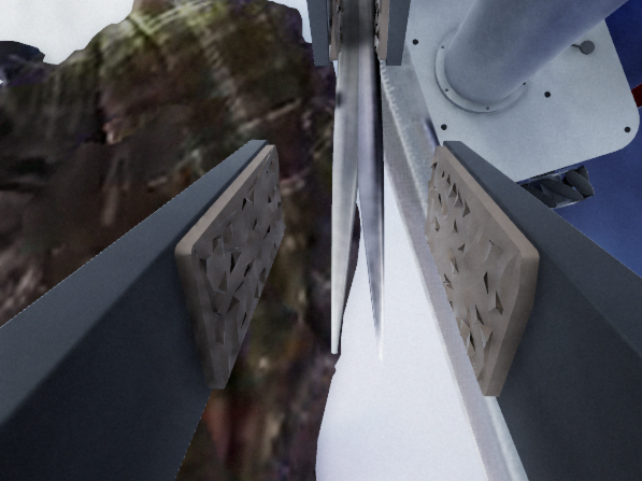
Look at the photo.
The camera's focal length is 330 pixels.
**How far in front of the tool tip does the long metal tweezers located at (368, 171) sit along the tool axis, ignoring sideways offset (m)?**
Roughly 0.022 m.

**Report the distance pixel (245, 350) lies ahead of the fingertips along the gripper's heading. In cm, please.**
Roughly 5.8 cm.

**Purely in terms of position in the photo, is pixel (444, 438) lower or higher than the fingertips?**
Lower.

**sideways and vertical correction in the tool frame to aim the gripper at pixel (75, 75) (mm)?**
171 mm to the left / 16 mm up.

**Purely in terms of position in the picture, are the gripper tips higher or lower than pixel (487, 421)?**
Higher.

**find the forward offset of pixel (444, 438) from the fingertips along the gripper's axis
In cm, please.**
Roughly 4.2 cm.

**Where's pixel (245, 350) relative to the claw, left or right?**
Left.

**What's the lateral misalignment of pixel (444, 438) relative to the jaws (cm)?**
5.4 cm to the right.

